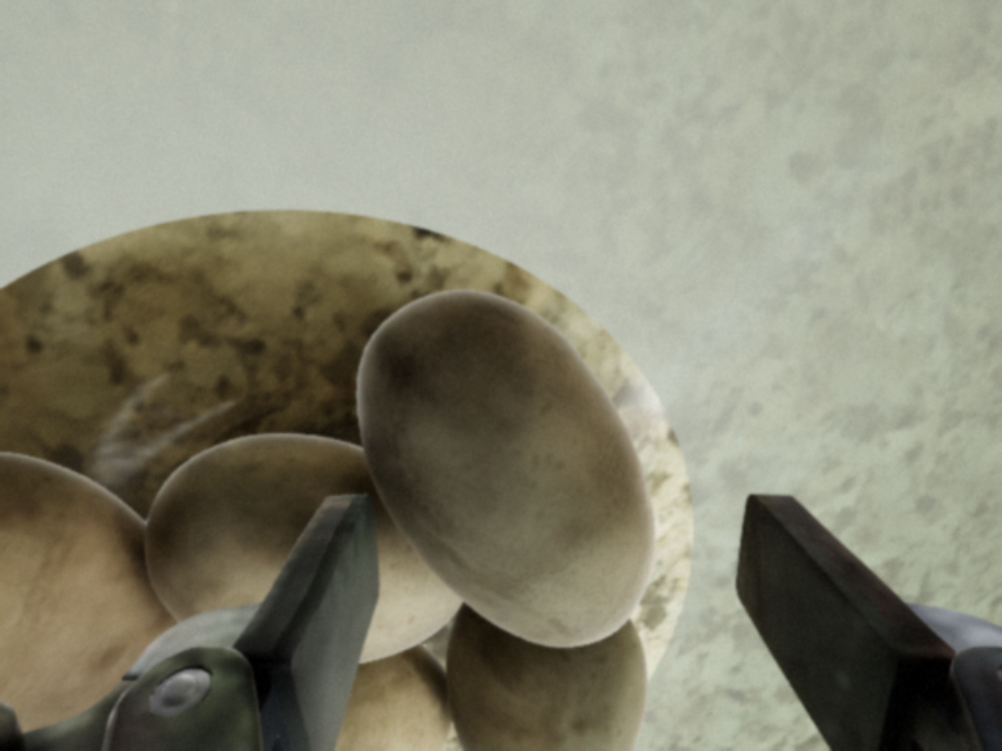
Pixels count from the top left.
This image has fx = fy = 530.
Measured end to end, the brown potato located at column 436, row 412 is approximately 8 centimeters.
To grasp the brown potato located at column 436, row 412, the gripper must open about 5 centimeters.
